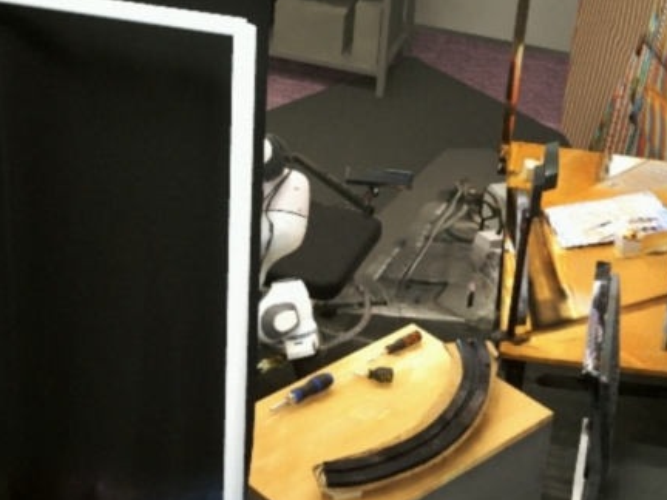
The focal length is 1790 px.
Q1. in the picture how much farther away the blue screwdriver near (308, 389) is than pixel (216, 88)
(a) 0.8 m
(b) 1.1 m
(c) 0.5 m
(d) 0.4 m
A1. b

Q2. Say the depth of the black curved track near (479, 361).
(a) 2.7 m
(b) 4.1 m
A2. b

Q3. Quick one: depth of pixel (484, 400)?
(a) 7.9 m
(b) 4.0 m
A3. b

Q4. distance from camera to pixel (111, 337)?
(a) 3.2 m
(b) 5.9 m
A4. a

